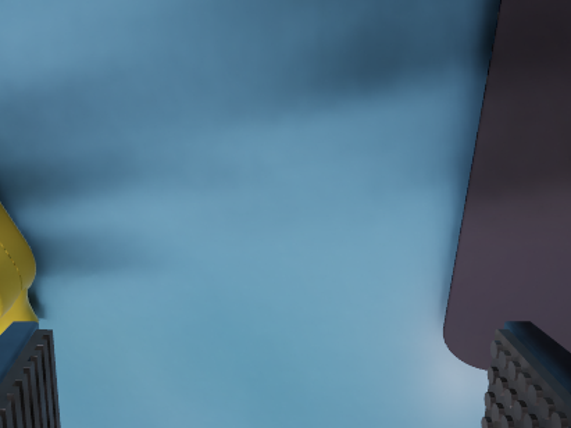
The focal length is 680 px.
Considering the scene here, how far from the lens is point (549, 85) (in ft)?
0.608

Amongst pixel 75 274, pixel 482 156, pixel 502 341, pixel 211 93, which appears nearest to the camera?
pixel 502 341

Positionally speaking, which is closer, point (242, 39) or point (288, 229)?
point (242, 39)

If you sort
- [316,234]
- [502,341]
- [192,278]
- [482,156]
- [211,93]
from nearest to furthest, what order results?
[502,341] < [482,156] < [211,93] < [316,234] < [192,278]

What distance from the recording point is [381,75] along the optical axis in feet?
0.689

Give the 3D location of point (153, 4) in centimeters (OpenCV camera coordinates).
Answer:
(-4.2, -6.7, 21.7)

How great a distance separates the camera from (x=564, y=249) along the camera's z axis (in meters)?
0.213

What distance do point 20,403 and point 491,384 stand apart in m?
0.083

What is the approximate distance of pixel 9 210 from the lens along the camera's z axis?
0.298 meters

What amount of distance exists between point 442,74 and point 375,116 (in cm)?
2.4

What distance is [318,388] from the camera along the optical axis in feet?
1.009

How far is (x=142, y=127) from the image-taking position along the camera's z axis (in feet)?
0.812

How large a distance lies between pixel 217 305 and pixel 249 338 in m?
0.022

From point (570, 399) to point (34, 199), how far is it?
243mm

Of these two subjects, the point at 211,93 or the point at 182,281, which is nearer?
the point at 211,93

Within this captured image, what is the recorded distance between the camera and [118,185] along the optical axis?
0.269 m

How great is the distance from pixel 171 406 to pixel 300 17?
228 millimetres

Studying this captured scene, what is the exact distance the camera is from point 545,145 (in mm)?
195

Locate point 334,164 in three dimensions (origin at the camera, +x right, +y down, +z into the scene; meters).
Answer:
(0.016, -0.017, 0.234)

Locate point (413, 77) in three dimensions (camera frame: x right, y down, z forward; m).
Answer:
(0.038, -0.041, 0.207)

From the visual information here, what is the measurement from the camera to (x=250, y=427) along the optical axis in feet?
1.124

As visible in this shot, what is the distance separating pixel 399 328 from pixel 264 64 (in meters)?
0.118
